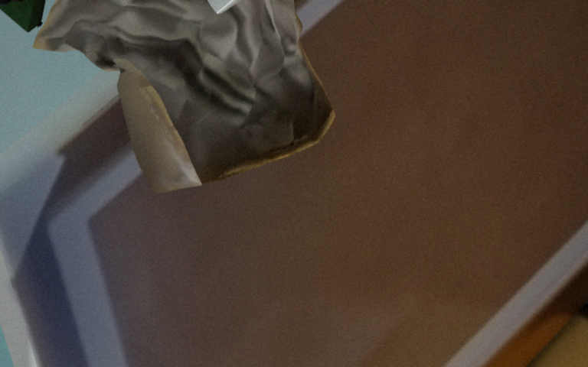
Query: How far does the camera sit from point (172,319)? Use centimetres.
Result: 102.9
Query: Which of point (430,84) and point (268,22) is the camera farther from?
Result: point (430,84)
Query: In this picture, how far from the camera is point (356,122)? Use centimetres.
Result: 109.0
